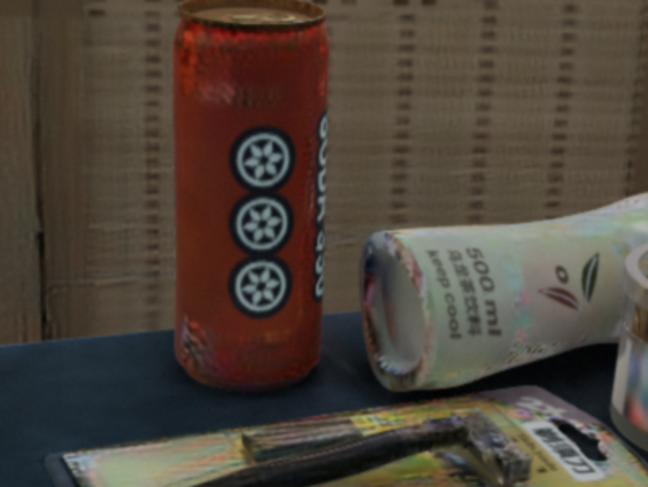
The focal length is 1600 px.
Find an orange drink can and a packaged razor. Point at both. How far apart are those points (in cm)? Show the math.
Orange drink can: at (245, 186), depth ≈ 58.1 cm
Packaged razor: at (492, 450), depth ≈ 52.9 cm
Gap in the image plane ≈ 12.7 cm
Depth gap = 58.1 − 52.9 = 5.2 cm
Straight-line distance = √(gap in the image plane² + depth gap²) = √(12.7² + 5.2²) = 13.7 cm
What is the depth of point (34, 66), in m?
1.18
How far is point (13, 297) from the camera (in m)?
1.24
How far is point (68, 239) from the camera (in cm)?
123.4
